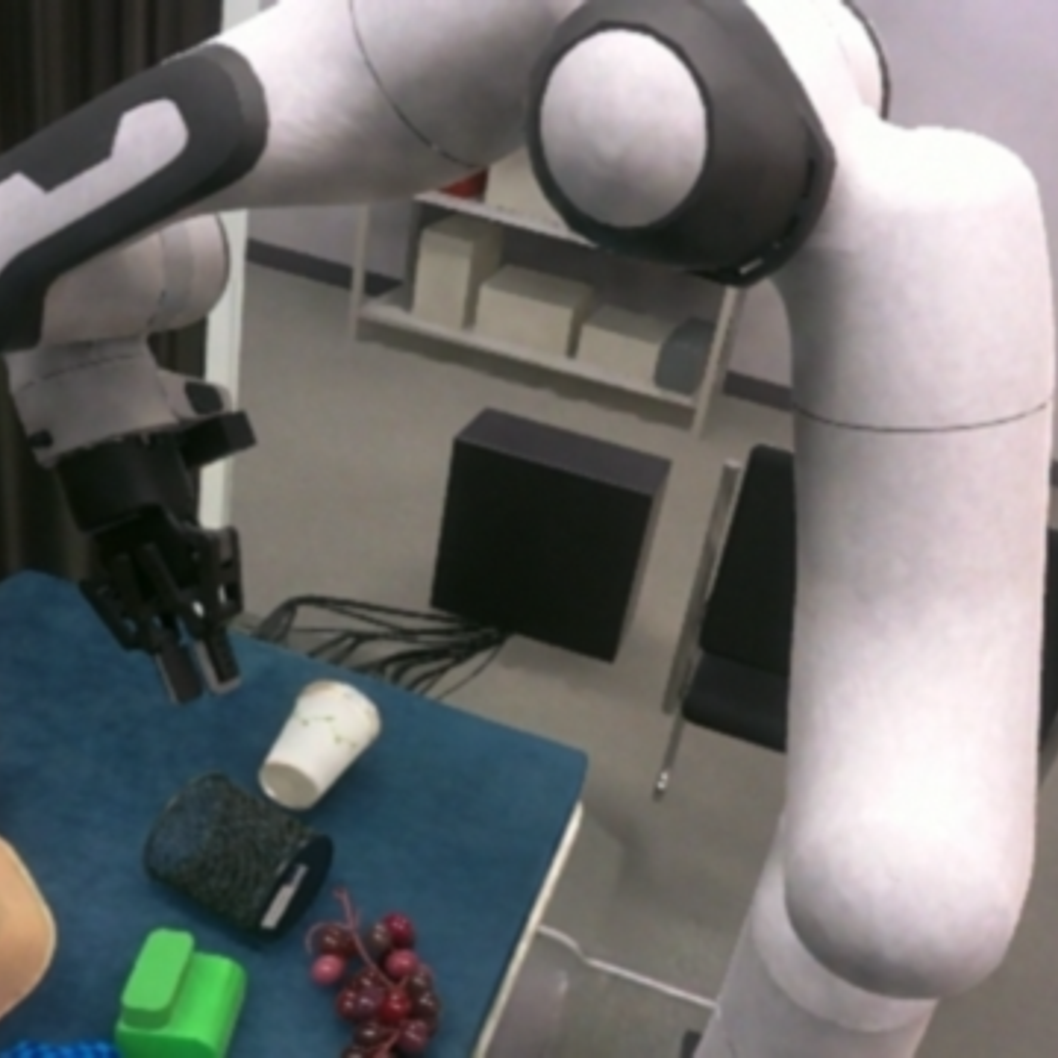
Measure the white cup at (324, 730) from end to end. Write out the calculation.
Real span ≈ 10.8 cm
Edge pixels: (265, 793), (359, 694)
Apparent span = √((359 − 265)² + (793 − 694)²) = 137 px
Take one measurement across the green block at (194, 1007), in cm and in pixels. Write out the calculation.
Real span ≈ 7.3 cm
Edge pixels: (126, 985), (234, 1021)
Apparent span = √((234 − 126)² + (1021 − 985)²) = 114 px
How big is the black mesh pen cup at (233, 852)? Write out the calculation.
Real span ≈ 12.9 cm
Edge pixels: (162, 812), (316, 898)
Apparent span = √((316 − 162)² + (898 − 812)²) = 176 px
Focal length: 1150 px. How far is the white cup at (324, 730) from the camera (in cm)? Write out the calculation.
Distance from the camera = focal length × real span / apparent span = 1150 × 10.8 / 137 = 90.7 cm
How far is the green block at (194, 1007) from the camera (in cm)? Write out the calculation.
Distance from the camera = focal length × real span / apparent span = 1150 × 7.3 / 114 = 73.6 cm
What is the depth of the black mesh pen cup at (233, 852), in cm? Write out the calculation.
Distance from the camera = focal length × real span / apparent span = 1150 × 12.9 / 176 = 84.3 cm
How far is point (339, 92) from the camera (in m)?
0.512
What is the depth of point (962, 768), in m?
0.472
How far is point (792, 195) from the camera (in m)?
0.419
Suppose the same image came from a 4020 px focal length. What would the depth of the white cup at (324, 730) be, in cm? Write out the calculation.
Distance from the camera = focal length × real span / apparent span = 4020 × 10.8 / 137 = 316.9 cm
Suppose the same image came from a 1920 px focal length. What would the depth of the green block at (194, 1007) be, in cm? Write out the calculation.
Distance from the camera = focal length × real span / apparent span = 1920 × 7.3 / 114 = 122.9 cm
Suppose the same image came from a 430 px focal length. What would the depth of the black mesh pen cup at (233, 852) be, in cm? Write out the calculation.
Distance from the camera = focal length × real span / apparent span = 430 × 12.9 / 176 = 31.5 cm
